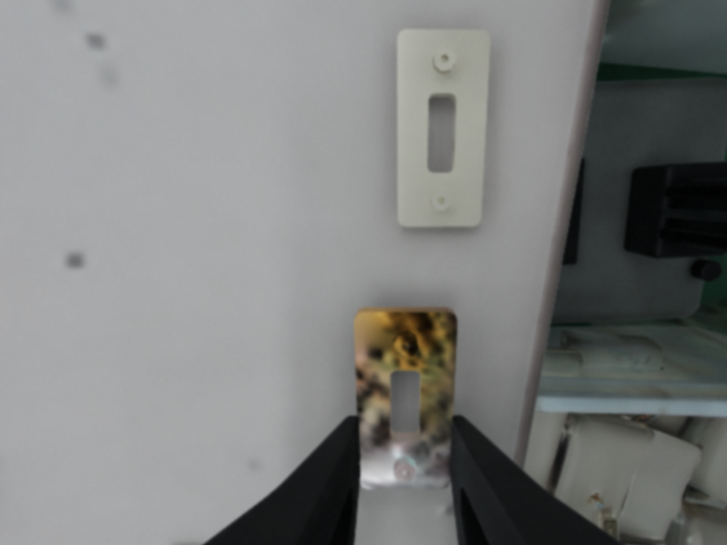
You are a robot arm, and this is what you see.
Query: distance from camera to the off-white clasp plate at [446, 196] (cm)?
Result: about 8.3 cm
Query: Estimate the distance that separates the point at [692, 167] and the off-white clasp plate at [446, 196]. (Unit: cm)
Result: about 65.9 cm
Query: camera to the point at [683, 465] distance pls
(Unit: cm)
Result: about 48.3 cm
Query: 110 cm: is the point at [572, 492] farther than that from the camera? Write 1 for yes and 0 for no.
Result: 0
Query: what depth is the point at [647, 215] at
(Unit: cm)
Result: about 51.5 cm
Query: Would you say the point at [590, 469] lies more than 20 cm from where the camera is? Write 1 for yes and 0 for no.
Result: 1
